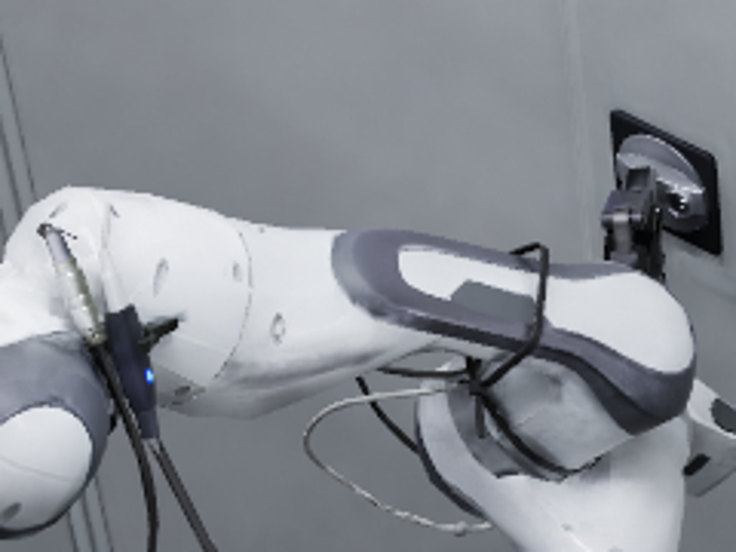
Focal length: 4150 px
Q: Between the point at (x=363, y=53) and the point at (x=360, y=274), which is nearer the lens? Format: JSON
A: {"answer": "point at (x=360, y=274)"}
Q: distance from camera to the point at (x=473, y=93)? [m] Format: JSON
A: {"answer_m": 2.80}
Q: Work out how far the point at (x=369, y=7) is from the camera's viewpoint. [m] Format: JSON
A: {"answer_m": 2.84}
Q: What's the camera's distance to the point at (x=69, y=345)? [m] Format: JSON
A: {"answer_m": 2.15}
